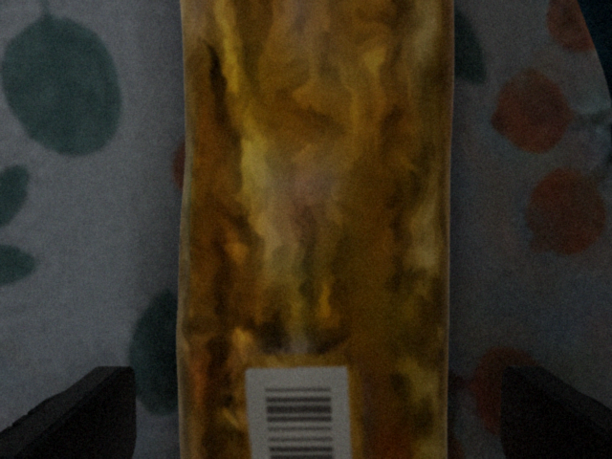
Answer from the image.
Work out how far pixel (166, 191) is from the camera's viewpoint.
[1] 71 millimeters
[2] 187 millimeters
[3] 115 millimeters
[4] 303 millimeters
[3]
Depth of pixel (360, 326) from the viewer?
[1] 272 millimeters
[2] 87 millimeters
[3] 186 millimeters
[4] 127 millimeters
[2]
What distance is pixel (515, 120) from the camera at?
[1] 225 millimeters
[2] 113 millimeters
[3] 57 millimeters
[2]
does pixel (210, 98) exceed 100 millimeters in distance from the camera
[1] Yes
[2] No
[2]
Is the camera more than 170 millimeters away from pixel (380, 404)?
[1] Yes
[2] No
[2]
Guess how far pixel (571, 44) is from the lens.
[1] 235 millimeters
[2] 112 millimeters
[3] 1029 millimeters
[4] 492 millimeters
[2]
